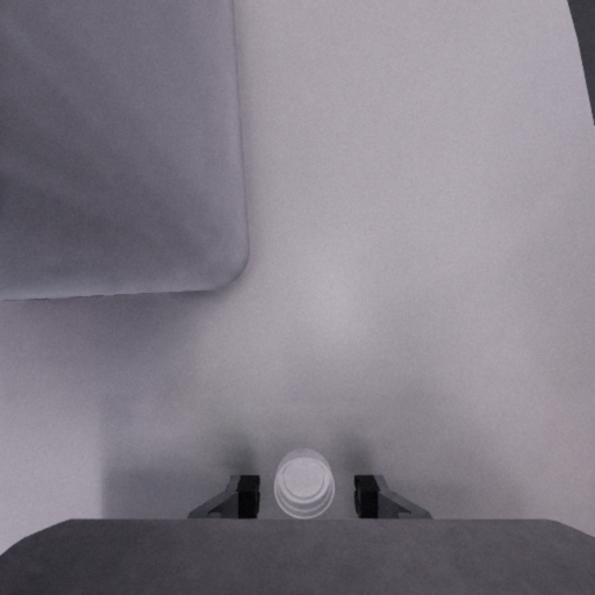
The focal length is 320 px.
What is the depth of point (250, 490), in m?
0.15
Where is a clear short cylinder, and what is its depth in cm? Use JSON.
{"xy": [301, 494], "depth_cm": 17.6}
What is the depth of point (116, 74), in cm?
4.2
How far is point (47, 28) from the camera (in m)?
0.03
